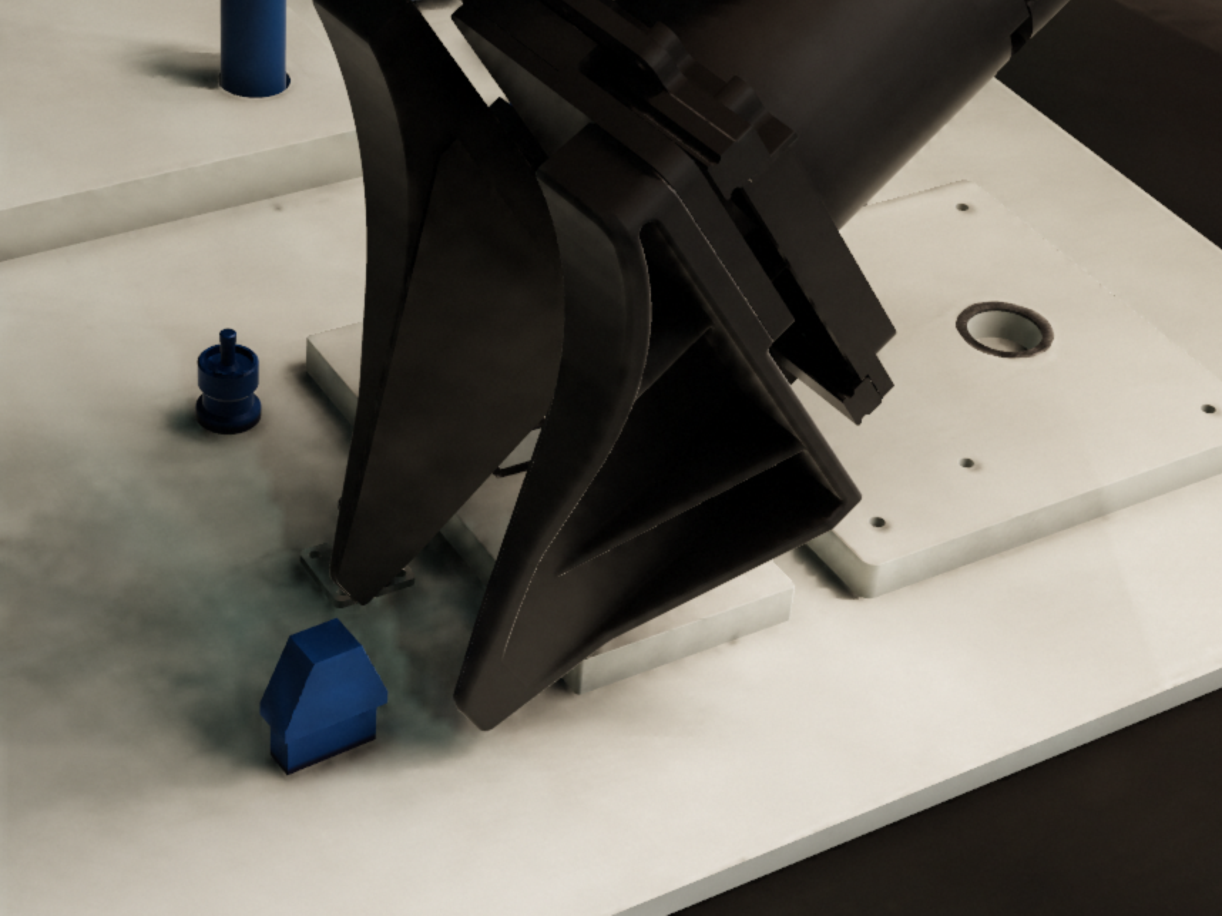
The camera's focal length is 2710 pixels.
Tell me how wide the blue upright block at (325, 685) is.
2.2 centimetres
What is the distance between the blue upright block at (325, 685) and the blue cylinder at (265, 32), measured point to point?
21.7 centimetres
